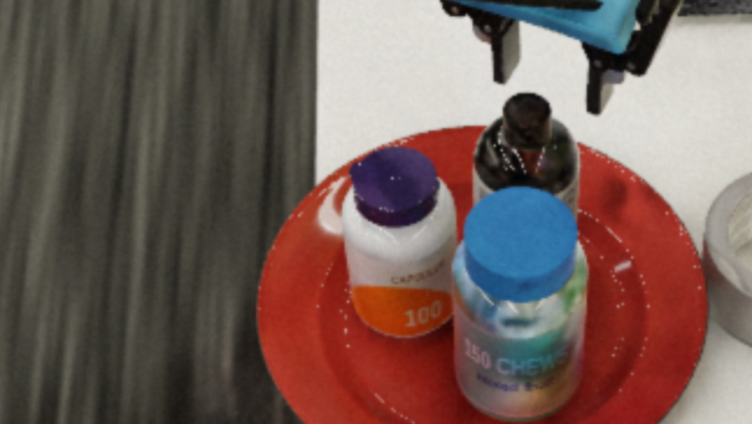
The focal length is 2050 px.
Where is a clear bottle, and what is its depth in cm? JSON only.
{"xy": [522, 366], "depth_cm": 109.4}
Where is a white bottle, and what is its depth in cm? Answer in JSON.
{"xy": [406, 299], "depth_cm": 114.6}
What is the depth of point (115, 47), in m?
2.33
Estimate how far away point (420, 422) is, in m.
1.15
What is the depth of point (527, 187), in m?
1.07
